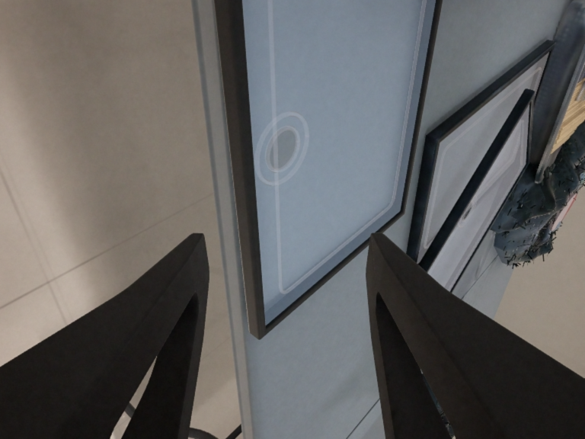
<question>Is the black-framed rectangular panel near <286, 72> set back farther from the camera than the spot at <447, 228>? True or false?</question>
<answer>false</answer>
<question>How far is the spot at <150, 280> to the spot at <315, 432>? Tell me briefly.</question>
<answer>Somewhere around 401 mm.</answer>
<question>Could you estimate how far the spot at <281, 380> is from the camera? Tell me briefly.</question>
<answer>Its depth is about 328 mm.</answer>
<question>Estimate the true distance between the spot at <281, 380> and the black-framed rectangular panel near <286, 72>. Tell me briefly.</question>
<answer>I'd say 223 mm.</answer>
